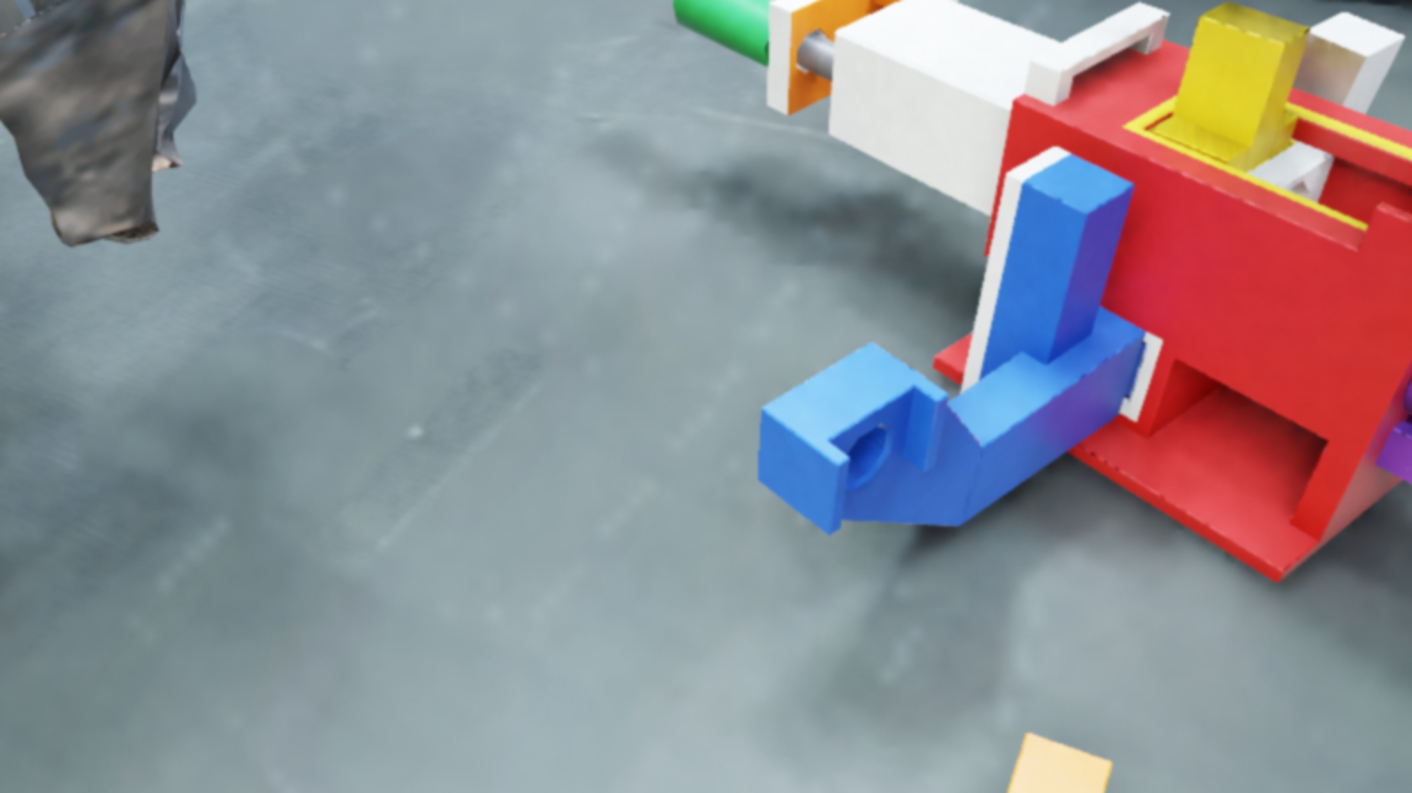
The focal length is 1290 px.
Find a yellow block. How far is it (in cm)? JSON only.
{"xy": [1257, 50], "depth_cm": 21.6}
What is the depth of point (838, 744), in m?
0.219
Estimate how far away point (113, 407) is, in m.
0.300
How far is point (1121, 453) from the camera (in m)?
0.255
